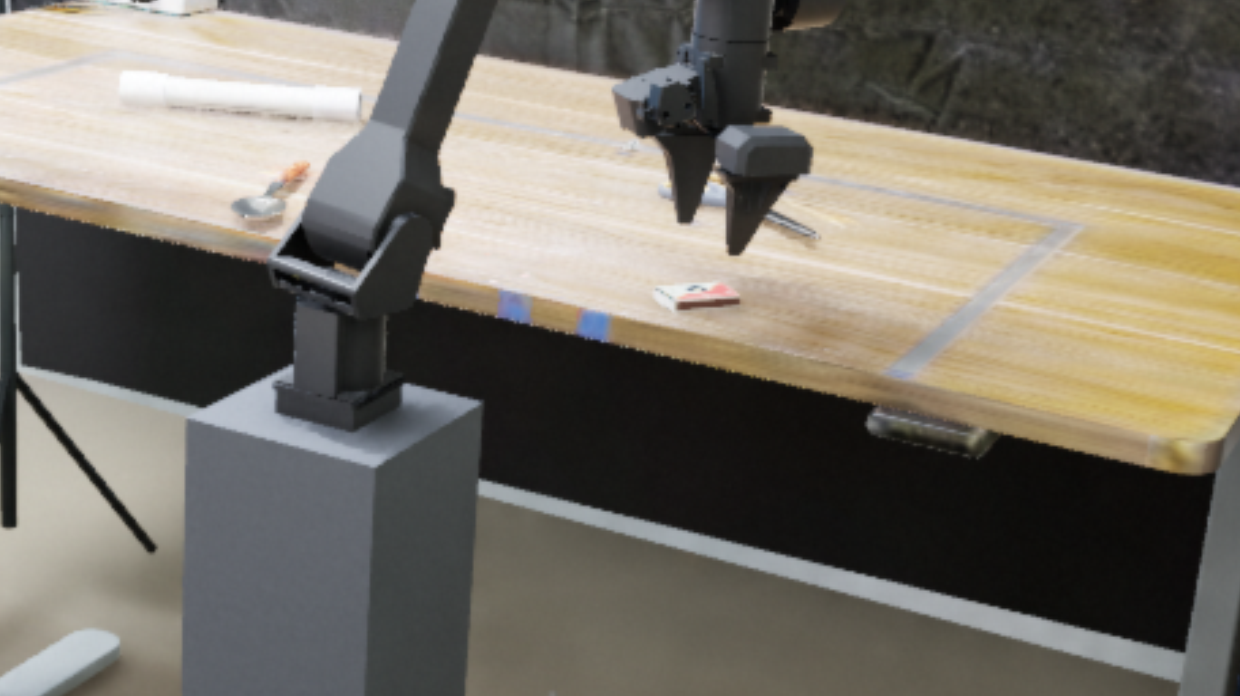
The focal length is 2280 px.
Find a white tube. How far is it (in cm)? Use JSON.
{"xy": [140, 91], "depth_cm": 220.8}
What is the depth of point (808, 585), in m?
3.348
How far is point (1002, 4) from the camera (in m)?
2.296
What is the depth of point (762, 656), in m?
3.120
